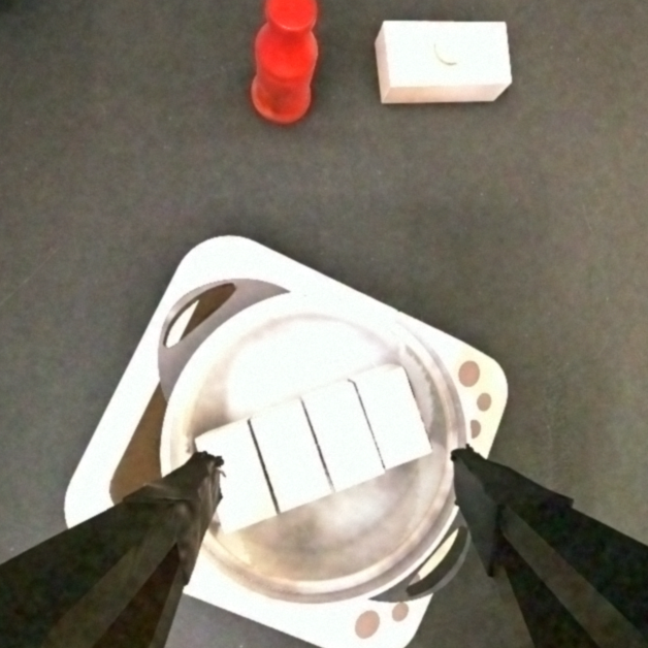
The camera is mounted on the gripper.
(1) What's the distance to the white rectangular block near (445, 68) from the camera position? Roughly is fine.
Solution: I'd estimate 29cm.
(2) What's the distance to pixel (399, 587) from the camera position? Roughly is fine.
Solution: I'd estimate 20cm.
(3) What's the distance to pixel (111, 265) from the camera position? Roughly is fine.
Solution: I'd estimate 28cm.
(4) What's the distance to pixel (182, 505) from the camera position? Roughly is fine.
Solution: I'd estimate 12cm.
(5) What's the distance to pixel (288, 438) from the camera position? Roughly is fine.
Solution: I'd estimate 20cm.
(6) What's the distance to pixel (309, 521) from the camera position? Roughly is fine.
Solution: I'd estimate 24cm.
